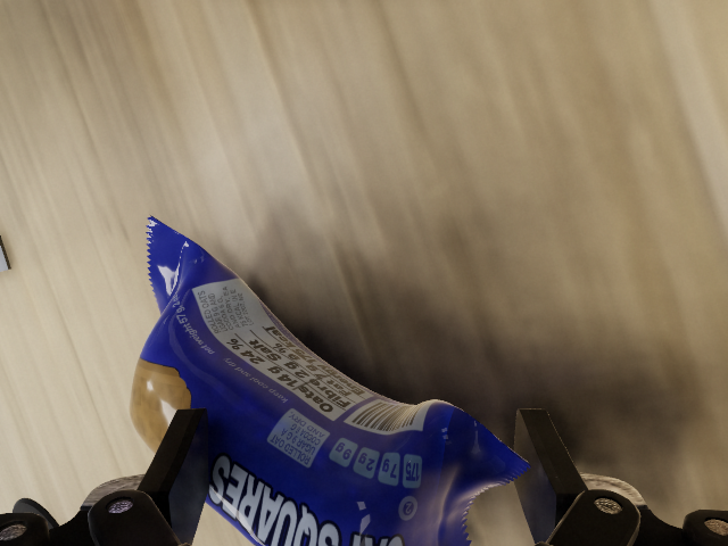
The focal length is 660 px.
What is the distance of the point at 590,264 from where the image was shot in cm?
15.3

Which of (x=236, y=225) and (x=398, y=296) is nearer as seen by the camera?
(x=398, y=296)

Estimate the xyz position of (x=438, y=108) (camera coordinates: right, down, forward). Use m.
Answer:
(0.019, -0.041, 0.167)

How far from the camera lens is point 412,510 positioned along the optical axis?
15.7cm

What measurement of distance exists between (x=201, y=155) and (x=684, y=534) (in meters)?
0.179

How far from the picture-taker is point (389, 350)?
0.198 metres

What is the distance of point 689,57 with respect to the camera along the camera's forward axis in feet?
0.427

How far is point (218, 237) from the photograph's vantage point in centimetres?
23.3

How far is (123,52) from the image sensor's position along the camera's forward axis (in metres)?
0.239

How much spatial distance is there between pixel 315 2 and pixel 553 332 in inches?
4.27

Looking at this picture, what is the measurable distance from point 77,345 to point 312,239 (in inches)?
6.76

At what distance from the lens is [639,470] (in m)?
0.159

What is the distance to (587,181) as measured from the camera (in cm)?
14.9

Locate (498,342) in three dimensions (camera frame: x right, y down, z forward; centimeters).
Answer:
(3.5, 1.8, 17.4)

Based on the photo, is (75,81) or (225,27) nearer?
(225,27)

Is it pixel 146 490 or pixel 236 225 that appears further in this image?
pixel 236 225

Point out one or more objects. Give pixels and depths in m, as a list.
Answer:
- blue packet [282,404]: 0.172 m

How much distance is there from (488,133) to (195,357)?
97mm
